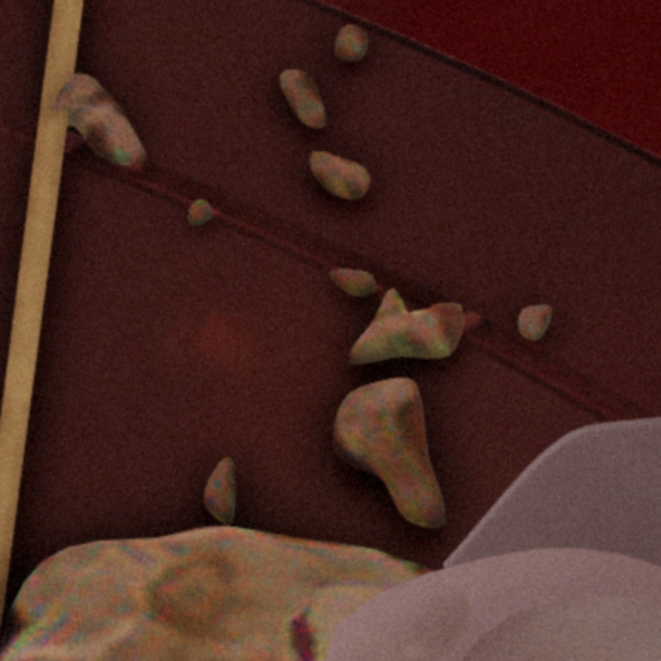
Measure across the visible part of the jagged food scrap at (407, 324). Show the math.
True size ~ 2.2 cm
Endpoints: (369, 327), (463, 320)
Size in pixels = sqrt((463 - 369)**2 + (327 - 320)**2) = 94 px
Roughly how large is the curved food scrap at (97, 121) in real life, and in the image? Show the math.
True size ~ 2.6 cm
Endpoints: (64, 85), (137, 163)
Size in pixels = sqrt((137 - 64)**2 + (163 - 85)**2) = 107 px
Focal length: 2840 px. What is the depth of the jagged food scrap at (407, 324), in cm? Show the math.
Depth = focal length * true size / size in pixels = 2840 * 2.2 / 94 = 66.5 cm
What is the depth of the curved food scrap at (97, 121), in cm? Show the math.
Depth = focal length * true size / size in pixels = 2840 * 2.6 / 107 = 69.0 cm
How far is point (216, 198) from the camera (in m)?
0.686
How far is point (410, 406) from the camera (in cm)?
64.0
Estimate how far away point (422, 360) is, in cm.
66.3
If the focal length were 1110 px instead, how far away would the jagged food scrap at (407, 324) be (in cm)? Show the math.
Depth = focal length * true size / size in pixels = 1110 * 2.2 / 94 = 26.0 cm
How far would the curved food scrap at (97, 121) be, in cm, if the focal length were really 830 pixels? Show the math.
Depth = focal length * true size / size in pixels = 830 * 2.6 / 107 = 20.2 cm
